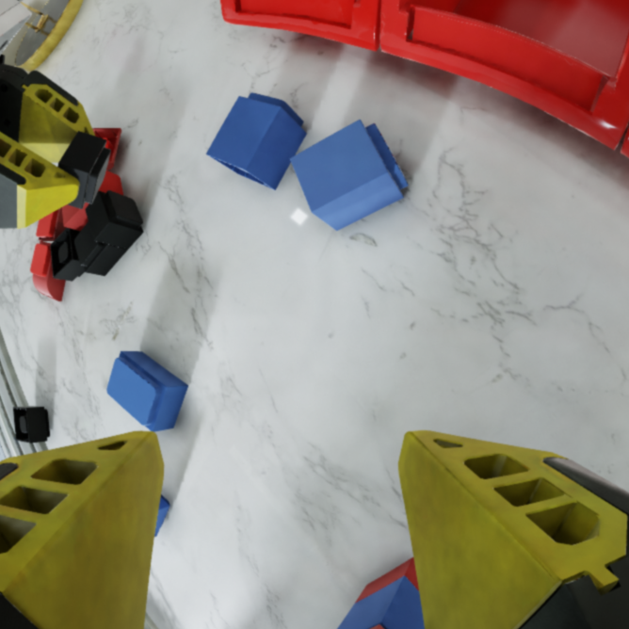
For my depth test, please say which of pixel column 137, row 624 and the blue toy brick at column 158, row 411 is the farther object. Answer in a sentence. The farther one is the blue toy brick at column 158, row 411.
Less than 35cm from the camera: is that where pixel column 384, row 281 is? Reply YES or NO. YES.
Is pixel column 306, row 326 in excess of 30cm from the lens? Reply YES or NO. NO.
